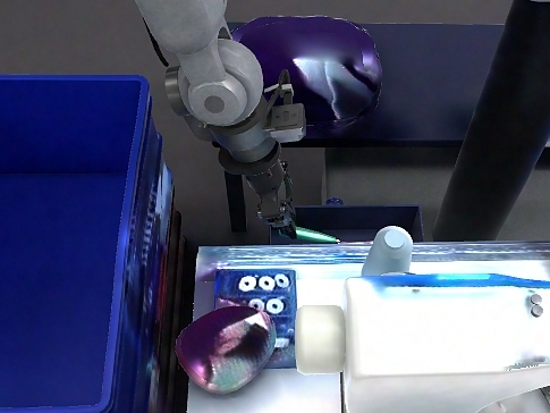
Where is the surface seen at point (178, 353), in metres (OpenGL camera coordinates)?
(-0.116, -0.178, -0.918)

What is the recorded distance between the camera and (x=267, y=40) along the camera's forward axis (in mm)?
1542

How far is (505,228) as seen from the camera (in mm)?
1542

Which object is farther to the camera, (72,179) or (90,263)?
(72,179)

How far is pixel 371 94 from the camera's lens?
4.868ft

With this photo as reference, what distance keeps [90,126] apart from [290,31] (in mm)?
465

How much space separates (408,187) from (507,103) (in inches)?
21.42

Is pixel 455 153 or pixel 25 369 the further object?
pixel 455 153

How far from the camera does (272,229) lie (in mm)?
1154

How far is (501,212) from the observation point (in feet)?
4.34

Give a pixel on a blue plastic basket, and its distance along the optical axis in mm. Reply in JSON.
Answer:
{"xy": [11, 348], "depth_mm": 1372}

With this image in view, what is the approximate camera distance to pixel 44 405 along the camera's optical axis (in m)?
1.32

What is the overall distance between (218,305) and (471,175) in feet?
1.76

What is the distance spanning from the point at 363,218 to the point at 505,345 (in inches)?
17.44

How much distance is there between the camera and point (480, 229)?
137.3 cm

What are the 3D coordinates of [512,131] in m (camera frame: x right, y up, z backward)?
(0.367, 0.117, -1.106)

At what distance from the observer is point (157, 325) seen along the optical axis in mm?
1394

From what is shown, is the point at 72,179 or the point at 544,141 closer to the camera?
the point at 544,141
